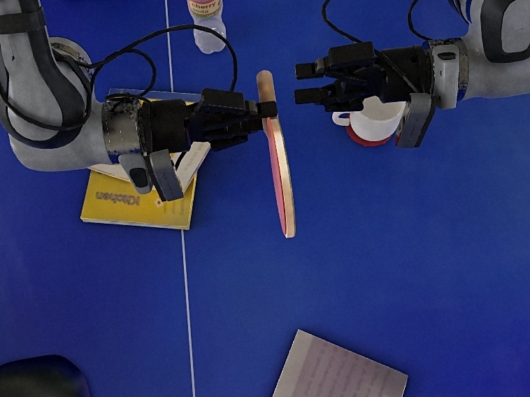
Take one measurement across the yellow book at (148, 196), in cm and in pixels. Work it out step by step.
Actual size ≈ 19.5 cm
Endpoints: (86, 192), (192, 200)
Size in the image = √((192 - 86)² + (200 - 192)²) = 106 px
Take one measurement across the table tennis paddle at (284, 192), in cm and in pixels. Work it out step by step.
Actual size ≈ 15.6 cm
Endpoints: (270, 117), (292, 236)
Size in the image = √((292 - 270)² + (236 - 117)²) = 121 px
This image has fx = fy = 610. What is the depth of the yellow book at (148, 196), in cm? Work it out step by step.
Depth = focal length · actual size / size in the image = 610 · 19.5 / 106 = 112.2 cm
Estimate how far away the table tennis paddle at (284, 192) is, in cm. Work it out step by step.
Depth = focal length · actual size / size in the image = 610 · 15.6 / 121 = 78.6 cm
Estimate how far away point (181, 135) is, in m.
0.829
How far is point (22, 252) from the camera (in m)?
1.095
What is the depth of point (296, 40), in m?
1.214
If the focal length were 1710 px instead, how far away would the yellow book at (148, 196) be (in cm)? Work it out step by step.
Depth = focal length · actual size / size in the image = 1710 · 19.5 / 106 = 314.6 cm
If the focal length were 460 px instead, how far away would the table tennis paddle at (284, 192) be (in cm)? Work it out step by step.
Depth = focal length · actual size / size in the image = 460 · 15.6 / 121 = 59.3 cm
